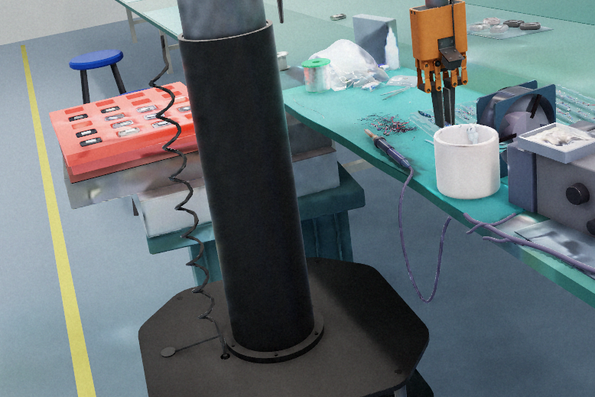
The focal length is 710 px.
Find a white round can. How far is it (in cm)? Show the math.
Position in the image: (479, 170)
Edges: (435, 163), (499, 159)
Size in pixels = sqrt((499 - 435)^2 + (163 - 159)^2) = 64 px
Physical size ≈ 8.6 cm
Depth = focal length * physical size / size in pixels = 710 * 8.6 / 64 = 95.4 cm
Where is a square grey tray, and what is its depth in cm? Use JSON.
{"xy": [578, 153], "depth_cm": 84.1}
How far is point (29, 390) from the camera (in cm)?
194.4
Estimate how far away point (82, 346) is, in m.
2.104
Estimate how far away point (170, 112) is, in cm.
175.0
